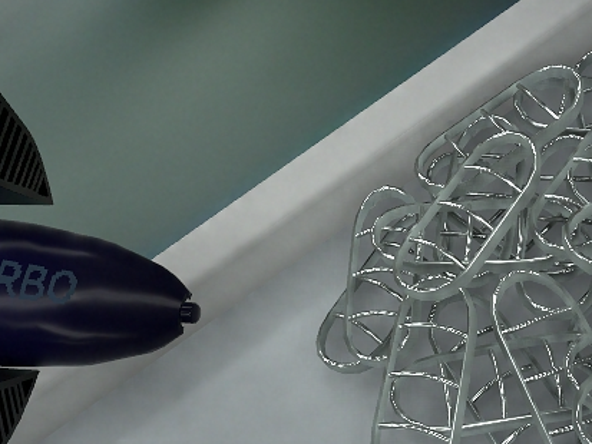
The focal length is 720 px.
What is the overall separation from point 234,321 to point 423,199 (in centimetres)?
6.9

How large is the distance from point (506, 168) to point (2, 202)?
0.135 metres

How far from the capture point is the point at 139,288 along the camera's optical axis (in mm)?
166

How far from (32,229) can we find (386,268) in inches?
3.67

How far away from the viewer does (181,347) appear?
0.735 ft

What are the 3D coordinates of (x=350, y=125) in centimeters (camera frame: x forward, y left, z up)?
(22.2, -1.7, 3.0)

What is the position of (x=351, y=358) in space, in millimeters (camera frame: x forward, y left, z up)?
(203, -16, -38)

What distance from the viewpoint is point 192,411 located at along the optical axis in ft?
0.694

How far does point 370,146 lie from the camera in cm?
21.5

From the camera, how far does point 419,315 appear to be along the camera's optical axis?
7.64 inches

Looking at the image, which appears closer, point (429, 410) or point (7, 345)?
point (7, 345)

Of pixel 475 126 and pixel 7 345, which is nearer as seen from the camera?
pixel 7 345

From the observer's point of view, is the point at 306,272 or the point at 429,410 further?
the point at 306,272

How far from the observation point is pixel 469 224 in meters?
0.193

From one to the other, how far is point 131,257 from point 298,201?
60 mm

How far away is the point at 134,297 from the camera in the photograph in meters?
0.165

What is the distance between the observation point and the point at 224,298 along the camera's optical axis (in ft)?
0.727

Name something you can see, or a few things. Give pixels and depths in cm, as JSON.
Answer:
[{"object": "blue-purple plastic casing", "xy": [12, 271], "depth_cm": 16.6}]
